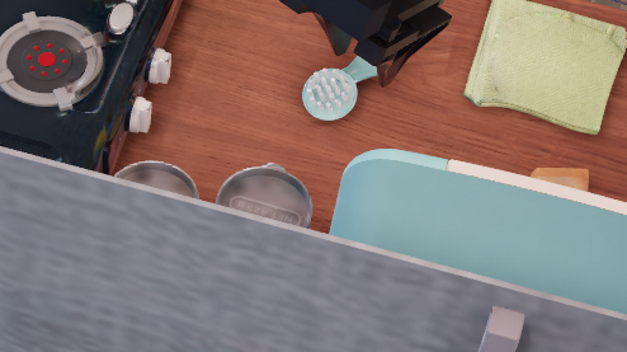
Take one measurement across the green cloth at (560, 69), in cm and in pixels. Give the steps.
Actual span ~ 10.6 cm
Endpoints: (478, 46), (612, 84)
Span in the image = sqrt((612 - 478)**2 + (84 - 46)**2) = 139 px
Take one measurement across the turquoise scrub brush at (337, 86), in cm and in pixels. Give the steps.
Actual span ~ 3.9 cm
Endpoints: (317, 71), (356, 100)
Span in the image = sqrt((356 - 317)**2 + (100 - 71)**2) = 49 px
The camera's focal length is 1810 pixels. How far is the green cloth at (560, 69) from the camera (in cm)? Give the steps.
Distance from the camera = focal length * actual span / span in the image = 1810 * 10.6 / 139 = 138.0 cm
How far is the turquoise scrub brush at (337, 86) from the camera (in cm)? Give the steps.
Distance from the camera = focal length * actual span / span in the image = 1810 * 3.9 / 49 = 144.1 cm
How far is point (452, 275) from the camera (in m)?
1.062
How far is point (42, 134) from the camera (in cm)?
129.4
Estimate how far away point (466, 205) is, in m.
1.145
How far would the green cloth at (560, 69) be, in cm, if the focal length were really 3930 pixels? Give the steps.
Distance from the camera = focal length * actual span / span in the image = 3930 * 10.6 / 139 = 299.7 cm
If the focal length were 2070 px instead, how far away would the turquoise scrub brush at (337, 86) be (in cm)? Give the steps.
Distance from the camera = focal length * actual span / span in the image = 2070 * 3.9 / 49 = 164.8 cm
